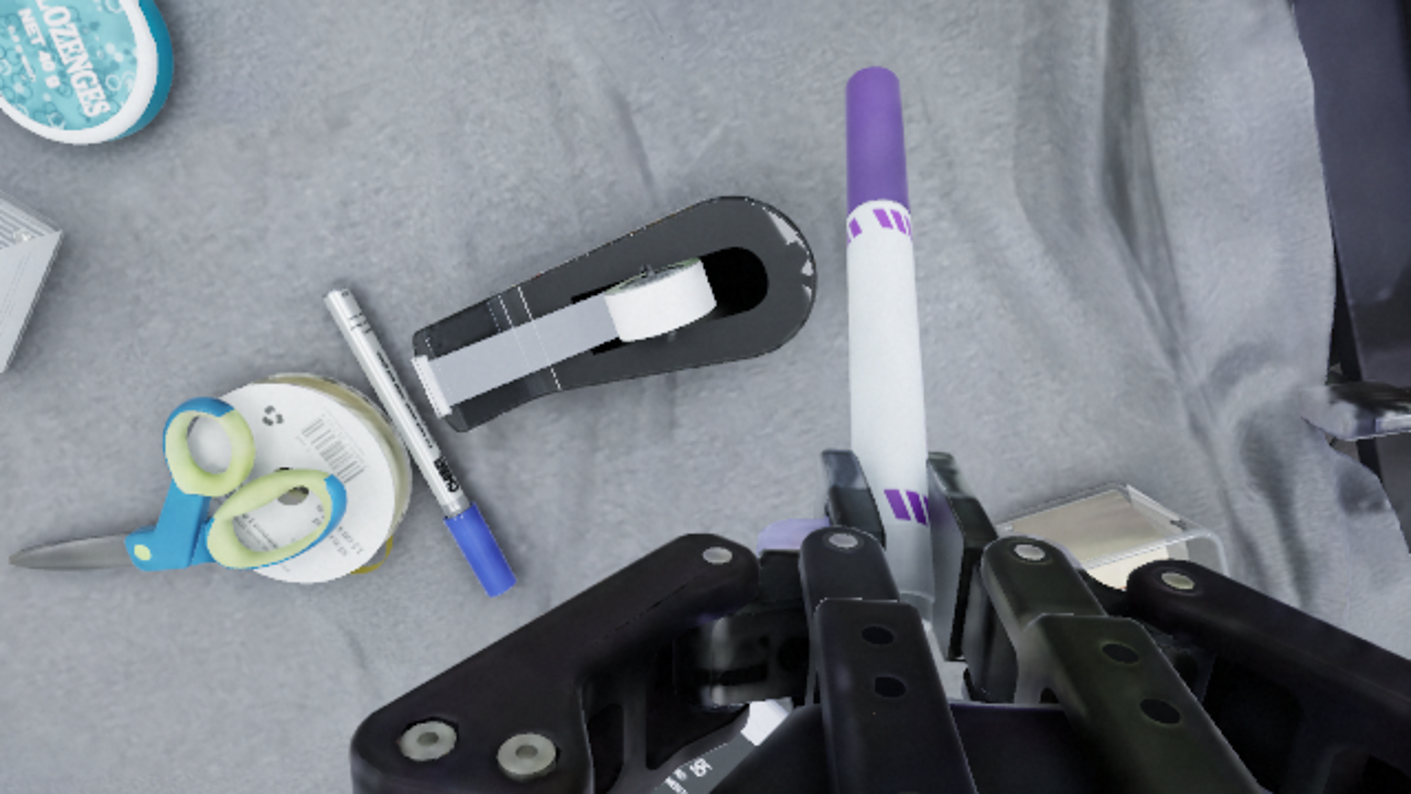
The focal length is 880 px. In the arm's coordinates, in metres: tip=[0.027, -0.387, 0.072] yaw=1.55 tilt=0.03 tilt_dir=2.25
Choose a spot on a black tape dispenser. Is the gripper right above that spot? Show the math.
Black tape dispenser: at (748, 270)
Spot straight below the gripper: (808, 316)
Error right in the picture ≈ -0.022 m
Error up in the picture ≈ 0.009 m
Picture right, in the arm's axes = (cos(yaw), sin(yaw)) = (cos(1.55), sin(1.55)) = (0.021, 1.000)
Picture up, in the arm's axes = (-sin(yaw), cos(yaw)) = (-1.000, 0.021)
Move = error right × picture right + error up × picture up = -0.022 × (0.021, 1.000) + 0.009 × (-1.000, 0.021) = (-0.009, -0.022) m
Goal = tip + move = (0.027, -0.387) + (-0.009, -0.022) = (0.018, -0.409) m
Distance to move = √((-0.009)² + (-0.022)²) = 0.024 m
Lined up (within 0.02 m)? 0.024 ≥ 0.02, so no
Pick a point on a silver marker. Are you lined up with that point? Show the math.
Silver marker: at (358, 331)
Spot straight below the gripper: (808, 316)
Error right in the picture ≈ -0.195 m
Error up in the picture ≈ -0.028 m
Picture right, in the arm's axes = (cos(yaw), sin(yaw)) = (cos(1.55), sin(1.55)) = (0.021, 1.000)
Picture up, in the arm's axes = (-sin(yaw), cos(yaw)) = (-1.000, 0.021)
Move = error right × picture right + error up × picture up = -0.195 × (0.021, 1.000) + (-0.028) × (-1.000, 0.021) = (0.024, -0.196) m
Goal = tip + move = (0.027, -0.387) + (0.024, -0.196) = (0.051, -0.583) m
Distance to move = √(0.024² + (-0.196)²) = 0.197 m
Lined up (within 0.02 m)? 0.197 ≥ 0.02, so no
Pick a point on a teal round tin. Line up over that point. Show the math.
Teal round tin: at (162, 47)
Spot straight below the gripper: (808, 316)
Error right in the picture ≈ -0.268 m
Error up in the picture ≈ 0.087 m
Picture right, in the arm's axes = (cos(yaw), sin(yaw)) = (cos(1.55), sin(1.55)) = (0.021, 1.000)
Picture up, in the arm's axes = (-sin(yaw), cos(yaw)) = (-1.000, 0.021)
Move = error right × picture right + error up × picture up = -0.268 × (0.021, 1.000) + 0.087 × (-1.000, 0.021) = (-0.093, -0.266) m
Goal = tip + move = (0.027, -0.387) + (-0.093, -0.266) = (-0.066, -0.653) m
Distance to move = √((-0.093)² + (-0.266)²) = 0.282 m
Lined up to begin with (within 0.02 m)? 0.282 ≥ 0.02, so no
